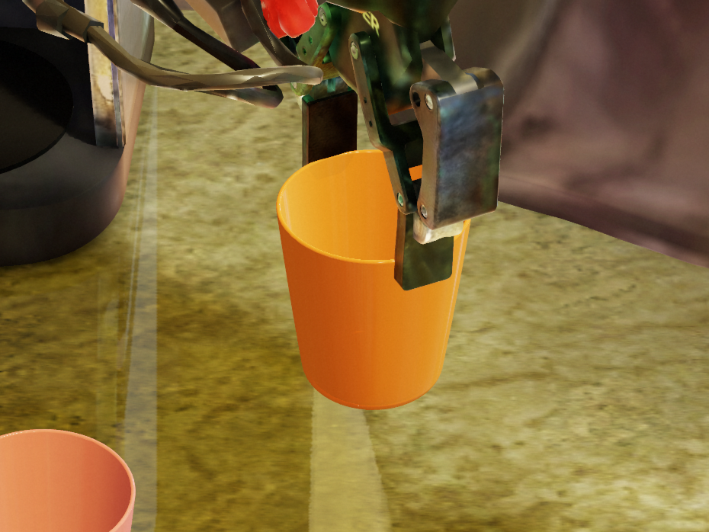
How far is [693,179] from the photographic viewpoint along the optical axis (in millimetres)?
1365

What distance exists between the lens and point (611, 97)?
1382 millimetres

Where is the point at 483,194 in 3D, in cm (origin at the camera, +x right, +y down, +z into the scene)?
(4.7, -2.6, 99.1)

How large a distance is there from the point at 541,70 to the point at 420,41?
41.5 cm

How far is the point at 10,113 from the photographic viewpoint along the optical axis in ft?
4.560

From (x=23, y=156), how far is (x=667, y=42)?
32.7 centimetres

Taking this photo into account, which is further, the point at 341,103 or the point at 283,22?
the point at 341,103

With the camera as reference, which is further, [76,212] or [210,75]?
[76,212]

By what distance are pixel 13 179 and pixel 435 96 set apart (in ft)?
1.436

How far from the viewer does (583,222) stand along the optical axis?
4.531 feet

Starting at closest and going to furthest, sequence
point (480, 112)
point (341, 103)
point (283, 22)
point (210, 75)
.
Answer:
point (210, 75) < point (283, 22) < point (480, 112) < point (341, 103)

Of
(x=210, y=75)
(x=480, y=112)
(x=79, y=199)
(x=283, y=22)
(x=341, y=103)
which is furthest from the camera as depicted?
(x=79, y=199)

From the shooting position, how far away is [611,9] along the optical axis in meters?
1.369

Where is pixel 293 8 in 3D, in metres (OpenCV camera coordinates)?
(-0.020, -0.083, 0.880)

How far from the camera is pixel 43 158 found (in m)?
1.365

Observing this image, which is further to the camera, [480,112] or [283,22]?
[480,112]

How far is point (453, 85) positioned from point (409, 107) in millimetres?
55

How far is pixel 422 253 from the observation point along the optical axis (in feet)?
3.386

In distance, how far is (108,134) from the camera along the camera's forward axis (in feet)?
4.483

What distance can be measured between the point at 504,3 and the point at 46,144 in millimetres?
249

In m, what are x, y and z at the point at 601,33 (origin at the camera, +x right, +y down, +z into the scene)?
(0.124, -0.117, 1.374)

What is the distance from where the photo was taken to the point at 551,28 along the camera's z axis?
138.5 cm

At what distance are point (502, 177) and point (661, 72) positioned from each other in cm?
9.6
